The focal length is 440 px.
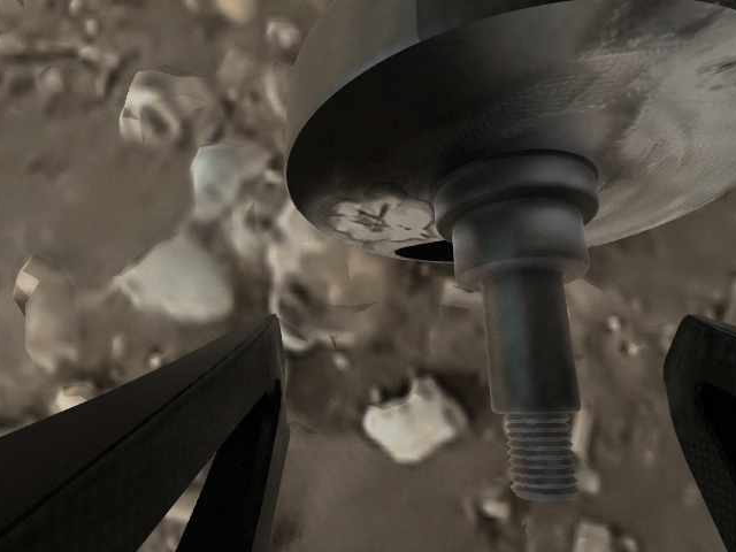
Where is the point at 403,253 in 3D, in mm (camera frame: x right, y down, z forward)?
(11, -7, 134)

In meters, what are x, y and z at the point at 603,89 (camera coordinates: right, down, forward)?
(0.035, -0.028, 0.064)

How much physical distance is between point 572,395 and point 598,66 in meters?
0.053

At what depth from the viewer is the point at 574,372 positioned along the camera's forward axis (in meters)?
0.079

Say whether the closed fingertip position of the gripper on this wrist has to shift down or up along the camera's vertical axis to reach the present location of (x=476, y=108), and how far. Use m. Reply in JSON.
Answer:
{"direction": "up", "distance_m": 0.039}

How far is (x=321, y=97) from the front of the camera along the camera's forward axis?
0.067 meters

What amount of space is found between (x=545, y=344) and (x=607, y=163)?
0.038m

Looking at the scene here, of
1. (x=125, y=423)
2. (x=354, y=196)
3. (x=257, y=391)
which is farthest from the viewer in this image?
(x=354, y=196)

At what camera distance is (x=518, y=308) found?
0.081 m

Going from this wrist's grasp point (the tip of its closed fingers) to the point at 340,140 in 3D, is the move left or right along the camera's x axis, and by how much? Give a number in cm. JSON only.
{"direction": "left", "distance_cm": 2.4}

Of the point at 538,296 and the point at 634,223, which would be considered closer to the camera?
the point at 538,296

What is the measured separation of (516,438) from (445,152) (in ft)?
0.176

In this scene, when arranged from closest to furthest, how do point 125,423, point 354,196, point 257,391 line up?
point 125,423, point 257,391, point 354,196

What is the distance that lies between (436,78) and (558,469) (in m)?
0.067

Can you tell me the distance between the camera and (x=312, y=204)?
0.100m

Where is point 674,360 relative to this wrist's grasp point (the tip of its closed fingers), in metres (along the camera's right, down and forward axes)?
(0.037, 0.003, -0.001)

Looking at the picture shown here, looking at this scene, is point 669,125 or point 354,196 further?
point 354,196

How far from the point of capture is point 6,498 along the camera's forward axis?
29mm

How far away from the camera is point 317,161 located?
83mm

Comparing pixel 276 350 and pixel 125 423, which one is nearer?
pixel 125 423

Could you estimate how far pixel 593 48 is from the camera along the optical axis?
56 mm

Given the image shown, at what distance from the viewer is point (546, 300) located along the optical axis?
0.080 m

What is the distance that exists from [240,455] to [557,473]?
2.07 inches

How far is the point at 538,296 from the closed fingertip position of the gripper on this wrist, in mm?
15

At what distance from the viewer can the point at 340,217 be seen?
0.351ft

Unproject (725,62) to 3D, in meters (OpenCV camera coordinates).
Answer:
(0.049, -0.029, 0.059)

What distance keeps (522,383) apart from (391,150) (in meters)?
0.048
